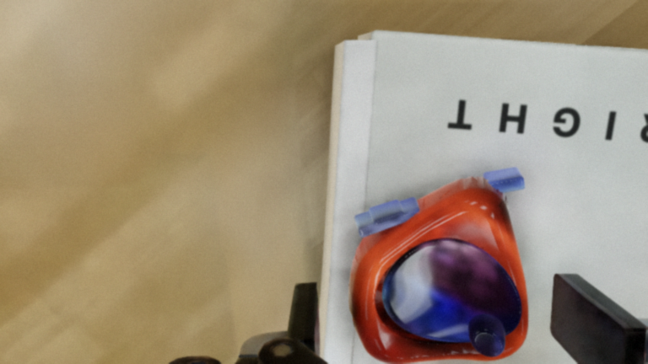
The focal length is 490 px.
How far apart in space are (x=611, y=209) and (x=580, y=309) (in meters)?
0.051

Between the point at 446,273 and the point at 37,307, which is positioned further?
the point at 37,307

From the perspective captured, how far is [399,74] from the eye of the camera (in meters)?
0.162

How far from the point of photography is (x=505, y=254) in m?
0.147

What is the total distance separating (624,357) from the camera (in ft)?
0.394

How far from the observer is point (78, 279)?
297mm

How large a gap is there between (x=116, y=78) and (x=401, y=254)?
19.9 cm

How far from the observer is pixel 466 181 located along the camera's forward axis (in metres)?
0.154

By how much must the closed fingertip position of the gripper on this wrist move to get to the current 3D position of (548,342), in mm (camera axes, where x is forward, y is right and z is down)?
(19, 49, 23)

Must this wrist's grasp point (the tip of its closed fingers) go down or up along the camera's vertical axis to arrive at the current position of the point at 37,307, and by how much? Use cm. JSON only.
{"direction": "down", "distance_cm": 3.9}

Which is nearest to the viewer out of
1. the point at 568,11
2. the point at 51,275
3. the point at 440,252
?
the point at 440,252

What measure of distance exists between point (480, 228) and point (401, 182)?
0.114ft

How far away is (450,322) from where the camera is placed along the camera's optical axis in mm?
148

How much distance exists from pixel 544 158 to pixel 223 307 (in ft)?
0.694

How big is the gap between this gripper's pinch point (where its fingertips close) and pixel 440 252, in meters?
0.028

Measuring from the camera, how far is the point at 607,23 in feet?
0.872

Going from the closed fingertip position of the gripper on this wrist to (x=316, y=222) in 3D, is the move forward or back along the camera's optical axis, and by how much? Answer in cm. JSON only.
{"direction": "forward", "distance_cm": 12.4}

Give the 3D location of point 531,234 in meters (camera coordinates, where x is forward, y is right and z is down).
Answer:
(0.174, 0.074, 0.019)

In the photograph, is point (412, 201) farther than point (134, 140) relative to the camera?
No

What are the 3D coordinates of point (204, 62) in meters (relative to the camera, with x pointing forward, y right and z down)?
(0.267, -0.065, -0.065)

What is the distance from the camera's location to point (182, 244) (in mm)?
293

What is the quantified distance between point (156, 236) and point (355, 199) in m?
0.166

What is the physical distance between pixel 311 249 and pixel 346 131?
142 millimetres

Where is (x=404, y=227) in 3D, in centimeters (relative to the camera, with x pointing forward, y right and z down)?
(14.9, 2.4, 1.4)

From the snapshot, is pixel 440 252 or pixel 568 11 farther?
pixel 568 11

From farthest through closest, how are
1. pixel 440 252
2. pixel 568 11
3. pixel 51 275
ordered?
pixel 51 275 → pixel 568 11 → pixel 440 252

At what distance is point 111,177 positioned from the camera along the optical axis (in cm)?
28.2
